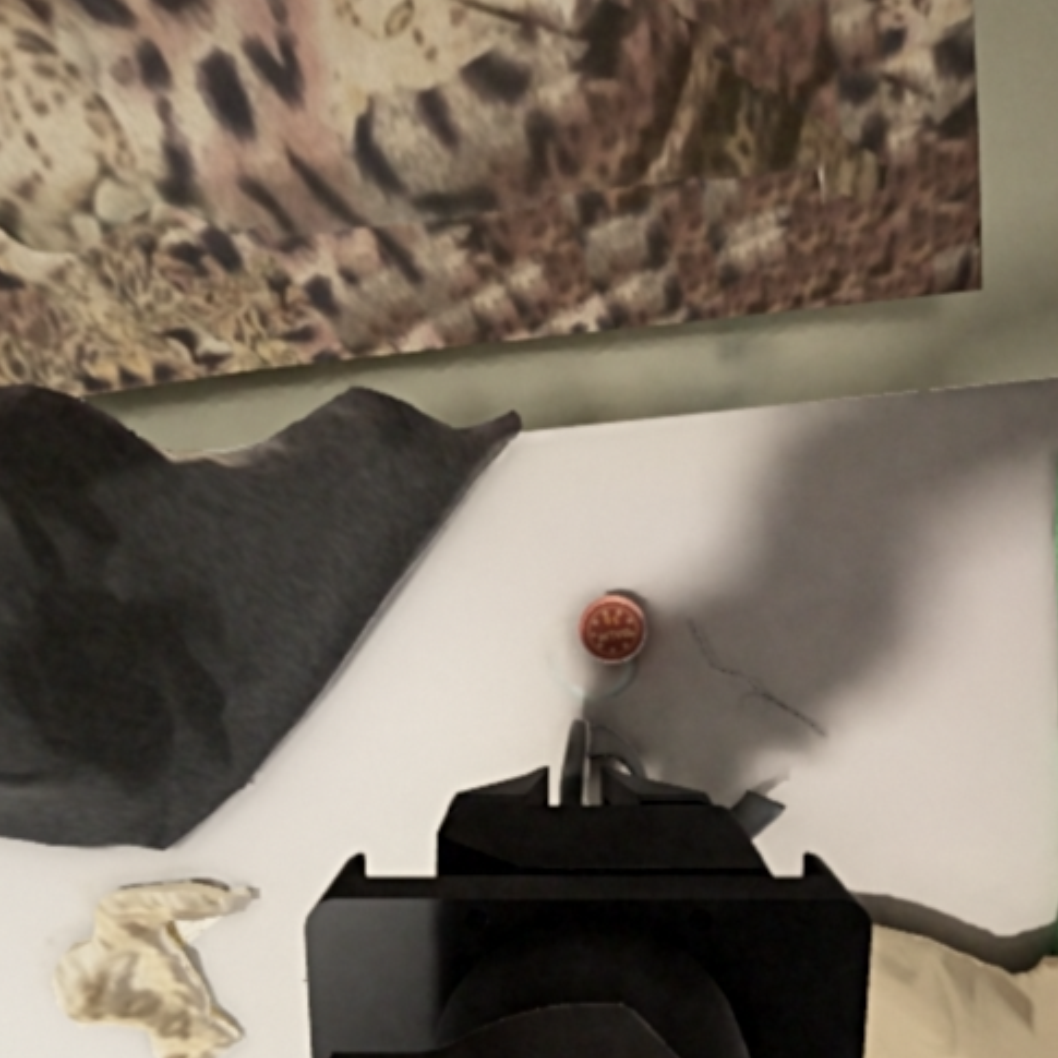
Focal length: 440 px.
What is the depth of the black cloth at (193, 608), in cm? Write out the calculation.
Actual span ≈ 17.8 cm
Opposite edges: (192, 828), (195, 449)
Span in pixels = √((195 - 192)² + (828 - 449)²) = 379 px
Depth = focal length × actual span / span in pixels = 440 × 17.8 / 379 = 20.7 cm
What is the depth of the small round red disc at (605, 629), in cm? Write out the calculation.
Actual span ≈ 2.9 cm
Opposite edges: (578, 629), (645, 629)
Span in pixels = 645 - 578 = 67 px
Depth = focal length × actual span / span in pixels = 440 × 2.9 / 67 = 19.0 cm
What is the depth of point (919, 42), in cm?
52.0
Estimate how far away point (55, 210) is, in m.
0.565
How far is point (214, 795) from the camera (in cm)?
20.7
